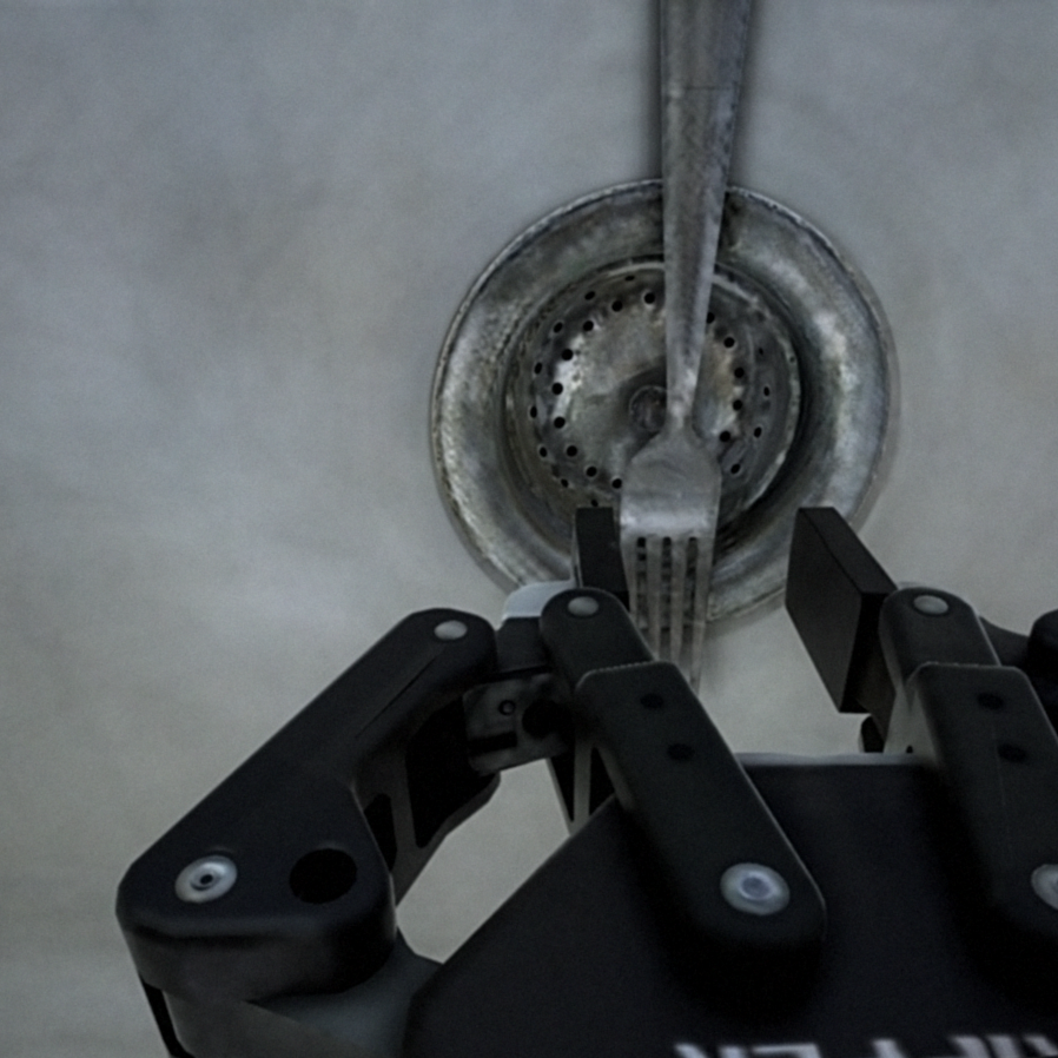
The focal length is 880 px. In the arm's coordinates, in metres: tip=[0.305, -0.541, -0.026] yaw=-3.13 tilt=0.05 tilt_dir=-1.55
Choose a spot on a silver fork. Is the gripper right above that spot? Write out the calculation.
Silver fork: at (699, 43)
Where the gripper would land: (658, 460)
Gap right in the picture: about 0.003 m
Gap up in the picture: about 0.090 m
Picture right, in the arm's axes = (cos(yaw), sin(yaw)) = (cos(-3.13), sin(-3.13)) = (-1.000, -0.012)
Picture up, in the arm's axes = (-sin(yaw), cos(yaw)) = (0.012, -1.000)
Move = gap right * picture right + gap up * picture up = 0.003 * (-1.000, -0.012) + 0.090 * (0.012, -1.000) = (-0.002, -0.090) m
New position = tip + move = (0.305, -0.541) + (-0.002, -0.090) = (0.303, -0.631) m
Distance to move = sqrt((-0.002)^2 + (-0.090)^2) = 0.090 m
Lined up (within 0.02 m)? 0.090 >= 0.02, so no
